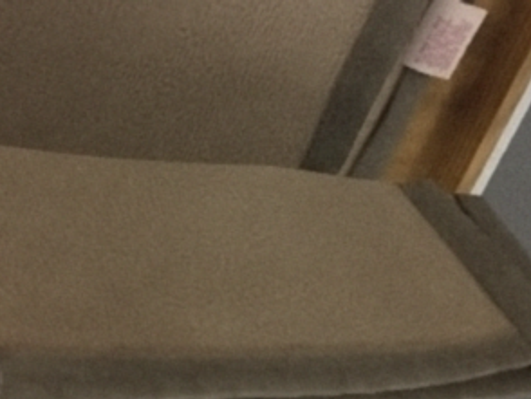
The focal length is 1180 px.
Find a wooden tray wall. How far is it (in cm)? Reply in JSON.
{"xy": [483, 132], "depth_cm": 43.8}
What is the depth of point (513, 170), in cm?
181.9
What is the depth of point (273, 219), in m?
0.32
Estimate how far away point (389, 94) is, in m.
0.42
